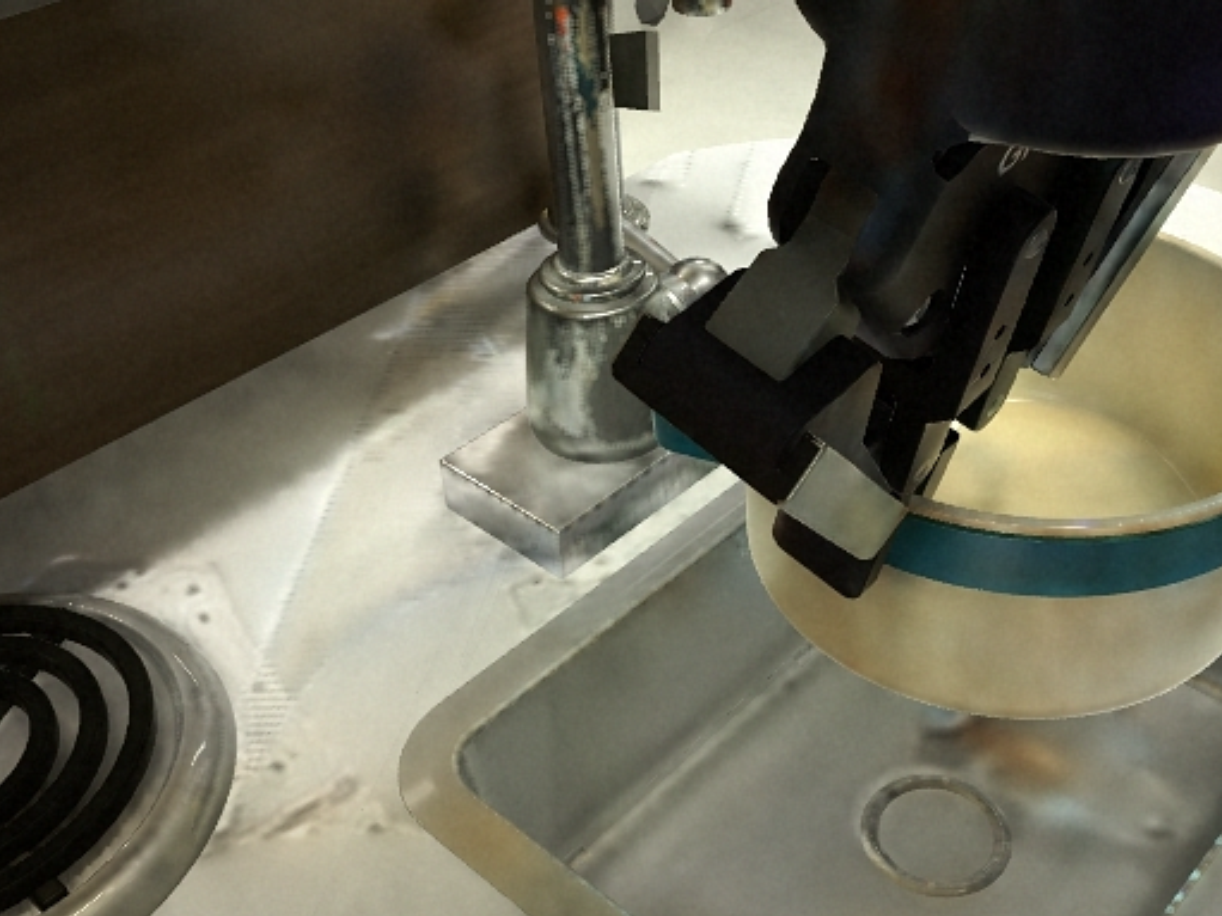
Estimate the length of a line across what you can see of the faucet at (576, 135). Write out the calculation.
Real span: about 1.8 cm
Endpoints: (545, 138), (614, 133)
Span in pixels = sqrt((614 - 545)^2 + (138 - 133)^2) = 69 px
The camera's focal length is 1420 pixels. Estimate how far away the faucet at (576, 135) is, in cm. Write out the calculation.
Depth = focal length * real span / span in pixels = 1420 * 1.8 / 69 = 37.0 cm
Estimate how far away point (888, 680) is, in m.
0.298
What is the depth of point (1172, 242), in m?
0.336
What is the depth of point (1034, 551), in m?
0.260
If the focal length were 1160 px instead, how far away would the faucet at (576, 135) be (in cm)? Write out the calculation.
Depth = focal length * real span / span in pixels = 1160 * 1.8 / 69 = 30.3 cm
